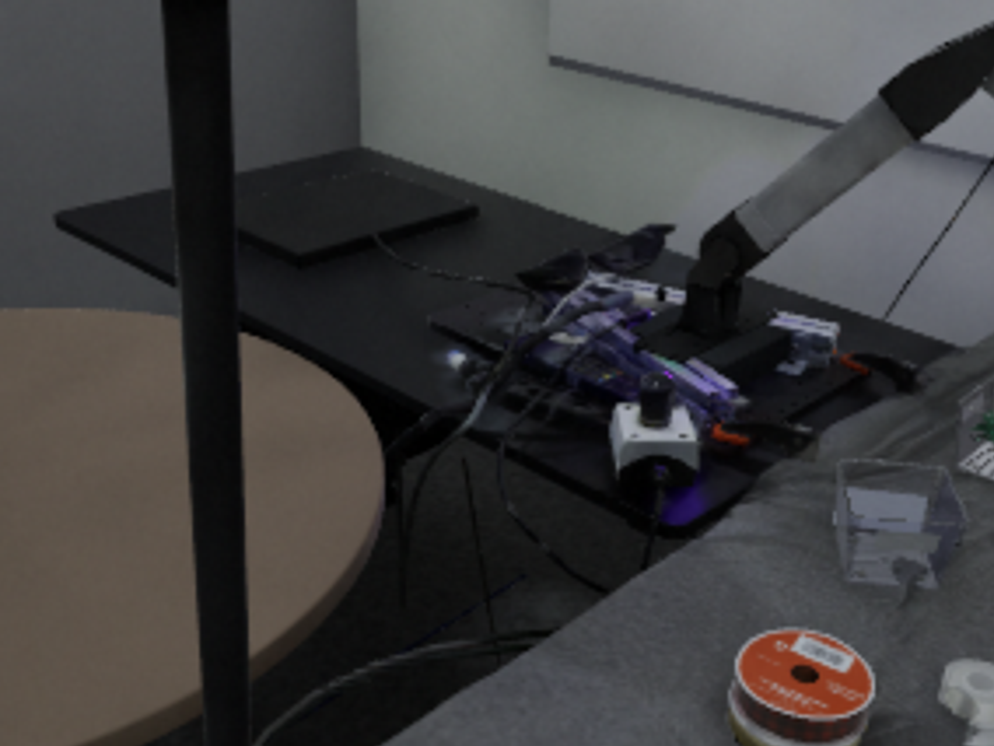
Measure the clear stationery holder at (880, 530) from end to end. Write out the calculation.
Actual span ≈ 11.3 cm
Edge pixels: (833, 520), (965, 529)
Apparent span = √((965 - 833)² + (529 - 520)²) = 132 px
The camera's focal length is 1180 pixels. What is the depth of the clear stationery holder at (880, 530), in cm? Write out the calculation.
Distance = focal length · actual span / apparent span = 1180 · 11.3 / 132 = 101.0 cm
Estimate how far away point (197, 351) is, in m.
0.534
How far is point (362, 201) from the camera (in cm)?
180.7
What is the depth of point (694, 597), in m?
1.007
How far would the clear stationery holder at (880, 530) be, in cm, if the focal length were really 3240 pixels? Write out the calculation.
Distance = focal length · actual span / apparent span = 3240 · 11.3 / 132 = 277.4 cm
